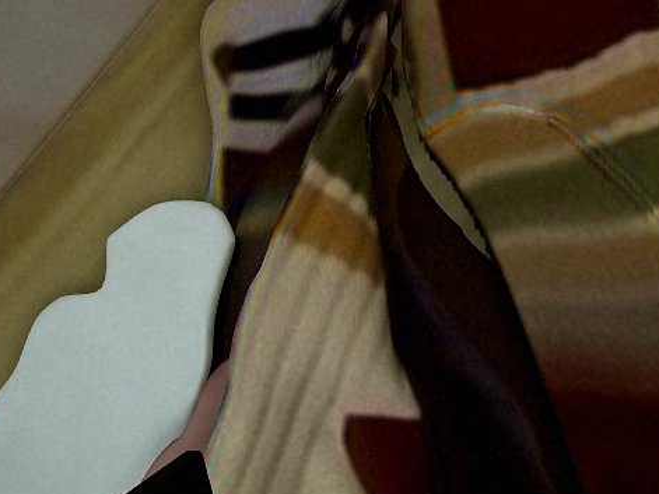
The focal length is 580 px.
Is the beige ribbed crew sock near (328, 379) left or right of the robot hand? Left.
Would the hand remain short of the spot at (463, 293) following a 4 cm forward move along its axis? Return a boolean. True
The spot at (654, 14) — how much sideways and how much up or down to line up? Right 7.5 cm; up 7.4 cm.
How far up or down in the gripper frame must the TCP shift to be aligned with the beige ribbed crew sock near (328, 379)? Down 2.4 cm.
